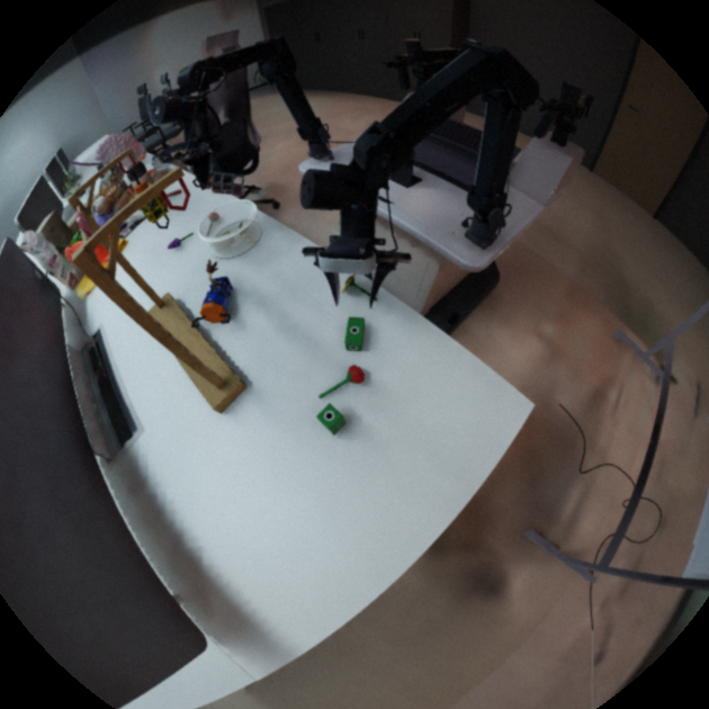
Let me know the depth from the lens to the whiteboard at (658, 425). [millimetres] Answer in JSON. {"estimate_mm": 744}
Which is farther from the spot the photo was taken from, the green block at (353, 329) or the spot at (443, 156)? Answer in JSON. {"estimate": "spot at (443, 156)"}
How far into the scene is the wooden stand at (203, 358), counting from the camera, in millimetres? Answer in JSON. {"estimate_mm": 497}
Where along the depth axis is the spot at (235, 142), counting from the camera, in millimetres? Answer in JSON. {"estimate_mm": 1271}
